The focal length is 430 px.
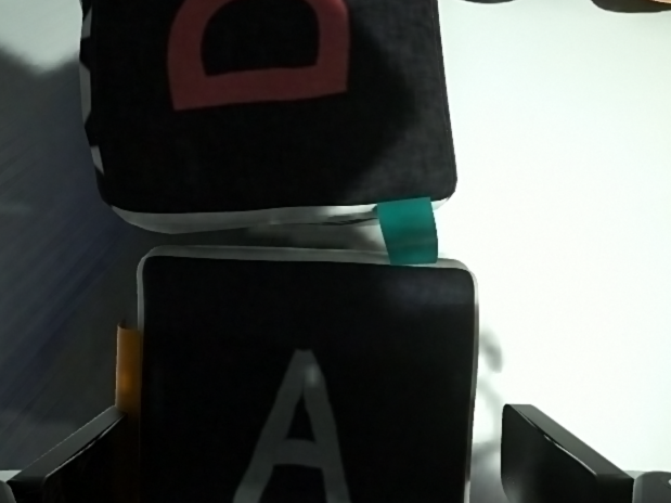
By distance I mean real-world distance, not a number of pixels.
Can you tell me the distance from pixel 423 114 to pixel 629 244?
13.3cm

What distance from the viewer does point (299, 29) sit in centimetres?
9.2

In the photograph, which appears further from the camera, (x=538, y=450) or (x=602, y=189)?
(x=602, y=189)

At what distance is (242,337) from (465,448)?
0.056 meters

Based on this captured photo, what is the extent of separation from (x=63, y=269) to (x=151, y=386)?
0.351 ft

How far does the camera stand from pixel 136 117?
0.292 ft

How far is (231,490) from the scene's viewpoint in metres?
0.093

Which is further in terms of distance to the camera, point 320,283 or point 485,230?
point 485,230

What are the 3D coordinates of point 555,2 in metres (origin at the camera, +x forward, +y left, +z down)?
(0.174, -0.088, -0.100)

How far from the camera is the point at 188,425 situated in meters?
0.093

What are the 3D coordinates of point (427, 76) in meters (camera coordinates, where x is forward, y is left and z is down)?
(0.094, -0.020, -0.038)

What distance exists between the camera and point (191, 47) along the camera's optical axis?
0.090 metres

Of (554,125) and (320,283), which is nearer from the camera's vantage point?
(320,283)

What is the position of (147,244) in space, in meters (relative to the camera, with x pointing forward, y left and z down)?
(0.172, 0.076, -0.003)

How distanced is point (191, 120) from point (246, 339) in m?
0.049

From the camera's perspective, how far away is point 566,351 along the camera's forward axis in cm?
17.7

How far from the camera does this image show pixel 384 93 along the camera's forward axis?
92mm

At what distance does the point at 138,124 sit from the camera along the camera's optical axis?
89mm

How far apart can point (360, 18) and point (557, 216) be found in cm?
12.4

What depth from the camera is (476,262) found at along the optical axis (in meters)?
0.176

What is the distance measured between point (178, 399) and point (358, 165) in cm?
6.4
